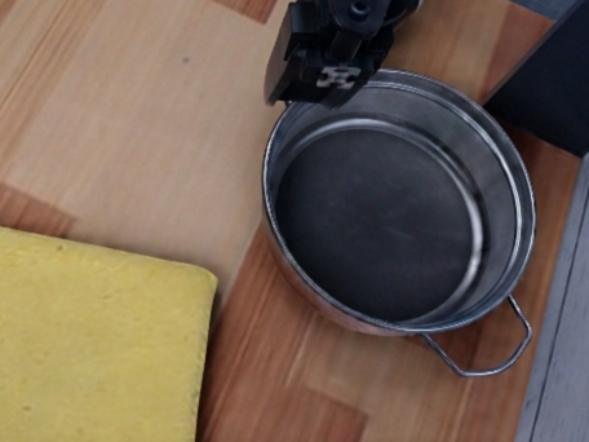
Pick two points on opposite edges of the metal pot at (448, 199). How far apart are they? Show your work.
Physical size ≈ 10.0 cm
Edges: (264, 149), (529, 262)
Apparent size = √((529 - 264)² + (262 - 149)²) = 288 px
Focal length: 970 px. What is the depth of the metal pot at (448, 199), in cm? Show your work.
Distance from the camera = focal length × physical size / apparent size = 970 × 10.0 / 288 = 33.7 cm
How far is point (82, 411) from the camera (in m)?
0.307
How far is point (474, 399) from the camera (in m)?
0.342
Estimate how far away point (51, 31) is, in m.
0.376
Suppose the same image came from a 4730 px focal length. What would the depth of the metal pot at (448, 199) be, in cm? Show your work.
Distance from the camera = focal length × physical size / apparent size = 4730 × 10.0 / 288 = 164.2 cm
